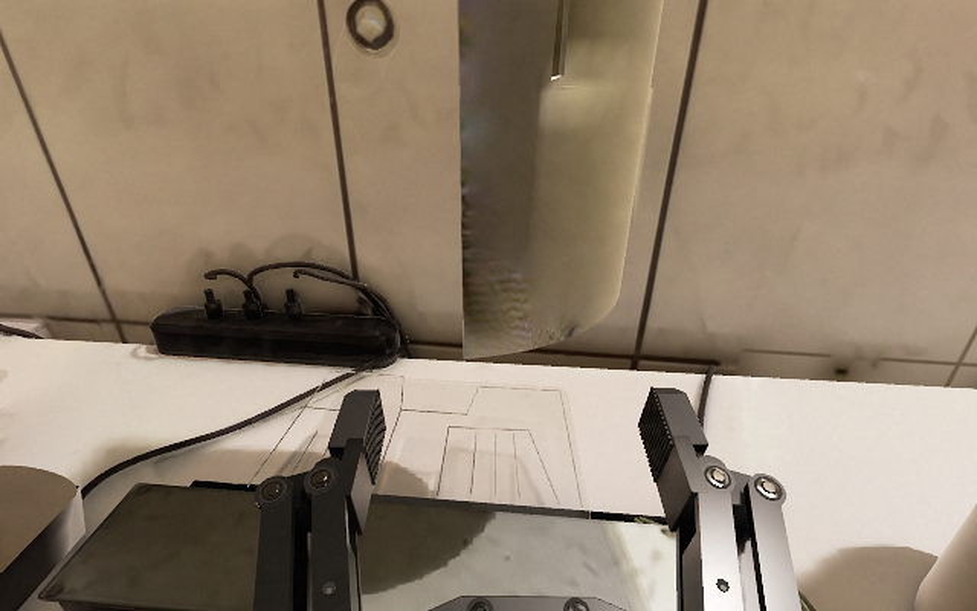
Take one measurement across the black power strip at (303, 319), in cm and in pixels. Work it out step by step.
Real span ≈ 27.7 cm
Edge pixels: (165, 310), (396, 326)
Span in pixels = √((396 - 165)² + (326 - 310)²) = 232 px
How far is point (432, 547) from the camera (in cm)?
23.1
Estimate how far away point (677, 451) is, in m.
0.111
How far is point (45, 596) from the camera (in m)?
0.212
